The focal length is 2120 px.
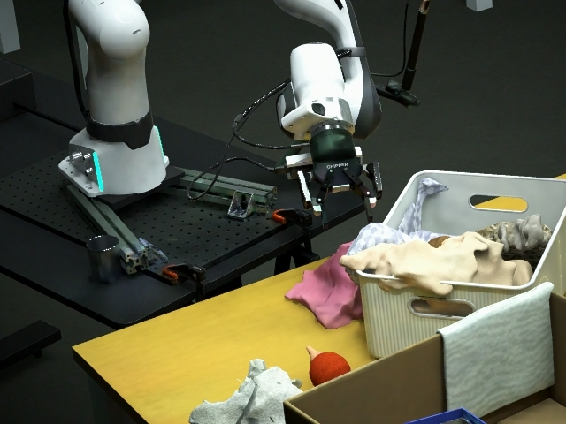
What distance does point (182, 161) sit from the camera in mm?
4187

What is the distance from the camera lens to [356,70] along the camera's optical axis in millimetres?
3733

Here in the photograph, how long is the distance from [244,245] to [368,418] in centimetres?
90.7

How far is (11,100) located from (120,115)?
2.068ft

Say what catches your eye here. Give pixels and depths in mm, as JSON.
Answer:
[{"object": "white towel", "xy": [492, 358], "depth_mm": 3040}, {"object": "steel cup", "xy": [108, 250], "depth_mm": 3723}]

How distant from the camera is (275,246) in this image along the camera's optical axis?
382.4cm

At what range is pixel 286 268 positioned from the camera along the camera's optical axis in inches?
155.50

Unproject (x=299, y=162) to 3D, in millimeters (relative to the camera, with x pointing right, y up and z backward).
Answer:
(28, 86, -3659)

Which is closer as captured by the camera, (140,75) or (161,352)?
(161,352)

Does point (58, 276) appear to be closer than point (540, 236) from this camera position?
No

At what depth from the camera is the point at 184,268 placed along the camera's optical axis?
370.1cm

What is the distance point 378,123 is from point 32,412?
4.660 feet

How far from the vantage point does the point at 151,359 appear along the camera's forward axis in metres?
3.515

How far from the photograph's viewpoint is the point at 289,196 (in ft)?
13.126

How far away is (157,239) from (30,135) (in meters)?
0.619

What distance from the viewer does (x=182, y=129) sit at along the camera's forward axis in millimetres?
4323

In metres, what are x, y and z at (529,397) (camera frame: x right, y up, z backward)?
(0.364, -0.274, -3.132)
